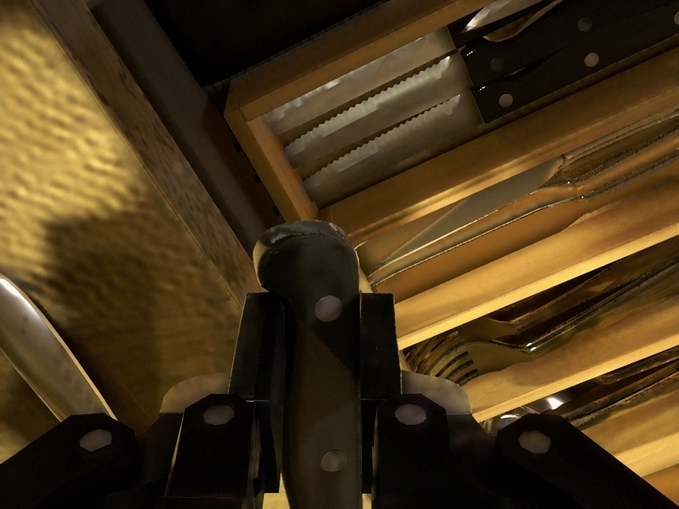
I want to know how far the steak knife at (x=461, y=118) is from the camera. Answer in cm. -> ~35.1 cm
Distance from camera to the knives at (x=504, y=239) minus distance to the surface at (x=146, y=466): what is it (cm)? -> ~24.8 cm
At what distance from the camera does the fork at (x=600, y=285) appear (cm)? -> ~37.8 cm
